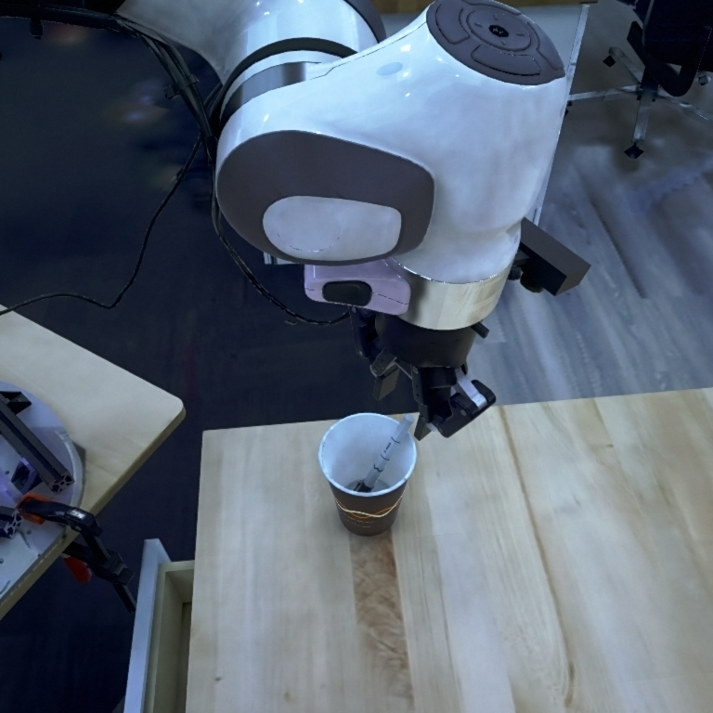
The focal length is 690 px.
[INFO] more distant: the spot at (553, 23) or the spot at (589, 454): the spot at (553, 23)
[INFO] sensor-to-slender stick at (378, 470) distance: 646 mm
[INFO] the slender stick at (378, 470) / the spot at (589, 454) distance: 249 mm
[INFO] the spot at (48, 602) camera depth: 1534 mm
